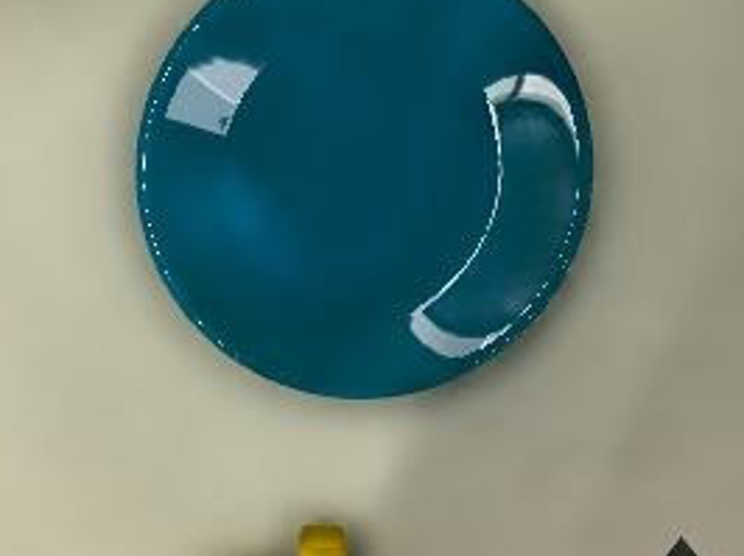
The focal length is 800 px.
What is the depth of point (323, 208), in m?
0.18
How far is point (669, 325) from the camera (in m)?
0.19
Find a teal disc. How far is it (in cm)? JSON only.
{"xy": [378, 177], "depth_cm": 18.0}
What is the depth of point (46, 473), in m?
0.19
